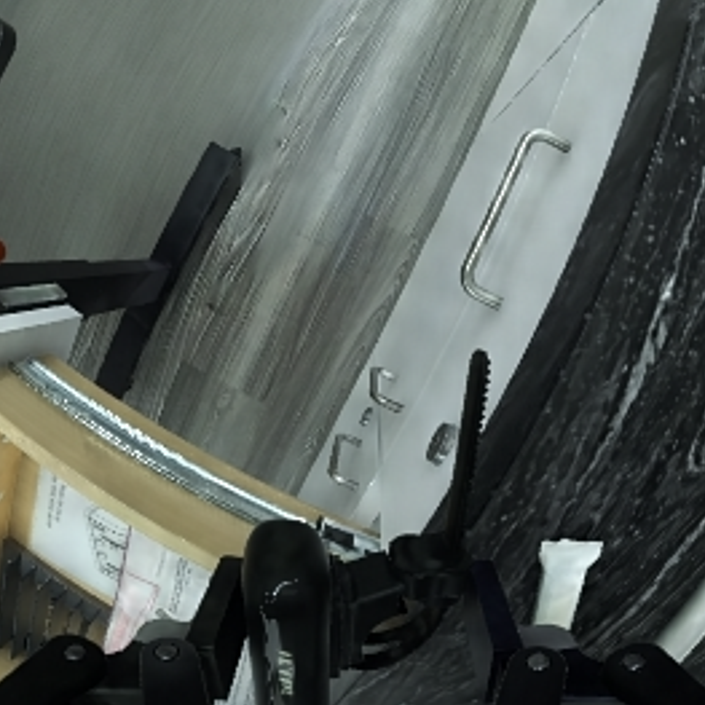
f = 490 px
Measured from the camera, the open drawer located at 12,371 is 28 cm away.
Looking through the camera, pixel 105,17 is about 89 cm away.
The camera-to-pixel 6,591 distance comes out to 33 cm.
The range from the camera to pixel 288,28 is 89 cm.
